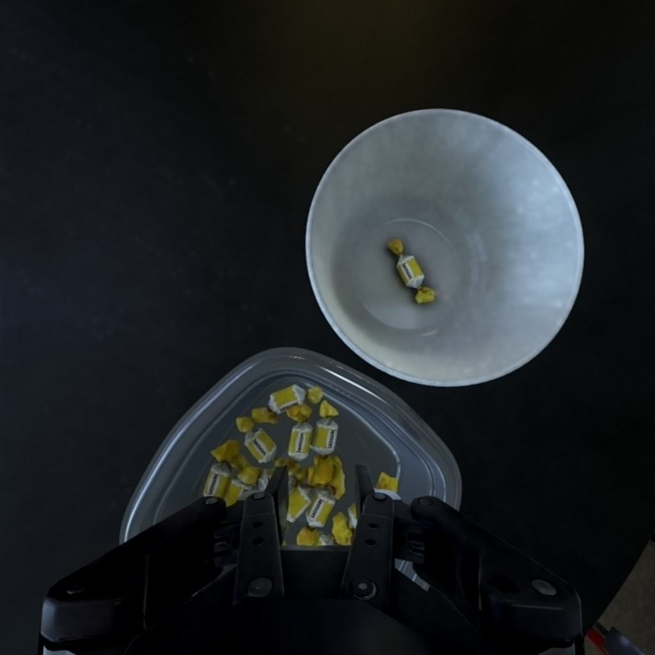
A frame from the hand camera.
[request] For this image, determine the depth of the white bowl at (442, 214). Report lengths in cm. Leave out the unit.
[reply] 23.5
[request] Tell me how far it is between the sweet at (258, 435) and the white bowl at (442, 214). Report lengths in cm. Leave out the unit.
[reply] 22.1
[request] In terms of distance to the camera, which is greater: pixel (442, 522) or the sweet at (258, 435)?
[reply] sweet at (258, 435)
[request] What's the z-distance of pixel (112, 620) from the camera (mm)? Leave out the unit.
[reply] 71
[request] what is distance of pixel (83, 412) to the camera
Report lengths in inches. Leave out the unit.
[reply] 8.5
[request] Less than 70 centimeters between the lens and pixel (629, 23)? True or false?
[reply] True.
